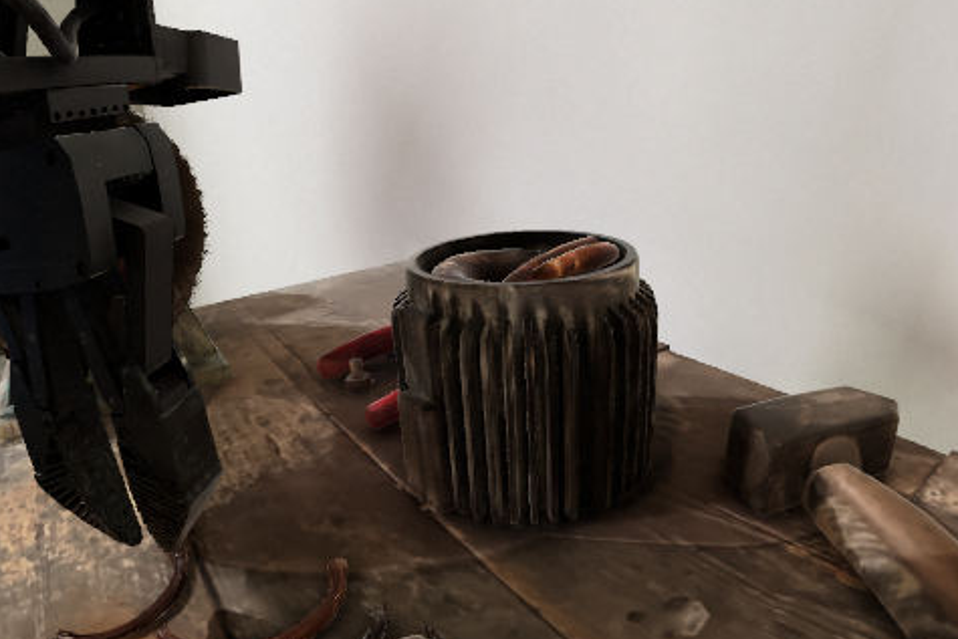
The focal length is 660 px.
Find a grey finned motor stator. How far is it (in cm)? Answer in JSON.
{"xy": [527, 412], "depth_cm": 29.2}
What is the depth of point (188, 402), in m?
0.228
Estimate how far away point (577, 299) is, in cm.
27.6
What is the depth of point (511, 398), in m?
0.279
